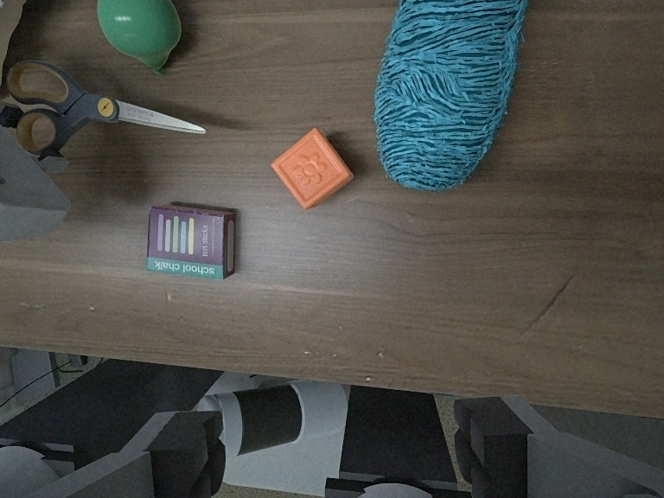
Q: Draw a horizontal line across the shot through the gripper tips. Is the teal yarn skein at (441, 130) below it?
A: No.
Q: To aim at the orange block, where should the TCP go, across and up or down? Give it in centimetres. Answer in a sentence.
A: Move 1.7 centimeters left and 11.0 centimeters up.
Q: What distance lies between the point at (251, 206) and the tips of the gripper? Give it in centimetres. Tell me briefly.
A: roughly 33.4 centimeters
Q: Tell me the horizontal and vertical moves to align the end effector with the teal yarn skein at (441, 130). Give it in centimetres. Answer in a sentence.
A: That's 8.2 centimeters right and 12.0 centimeters up.
